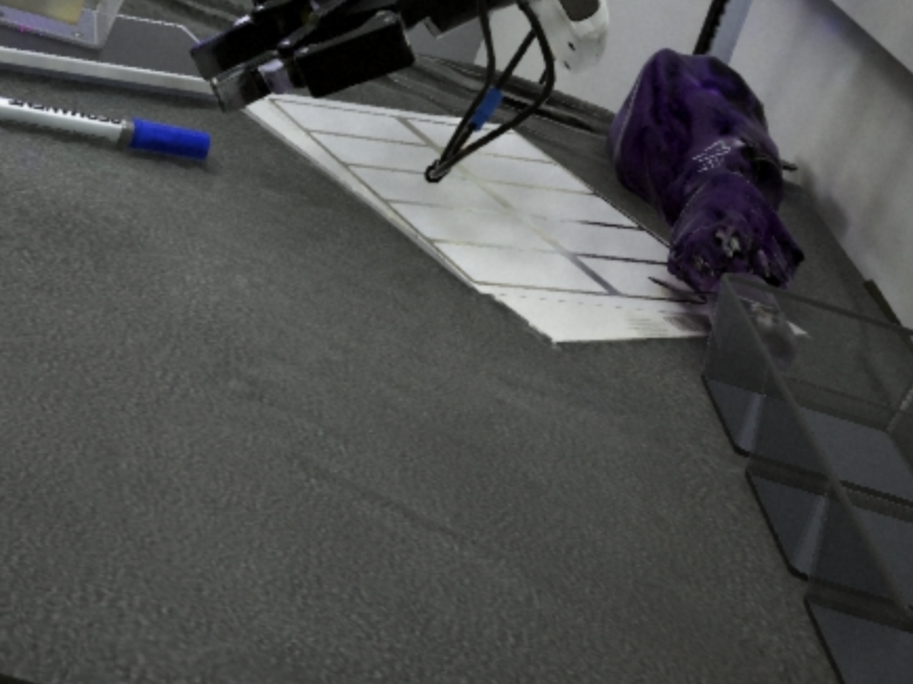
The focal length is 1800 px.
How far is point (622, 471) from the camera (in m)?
0.82
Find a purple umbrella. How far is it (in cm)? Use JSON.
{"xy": [725, 200], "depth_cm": 108.4}
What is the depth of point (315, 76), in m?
0.96
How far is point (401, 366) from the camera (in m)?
0.85
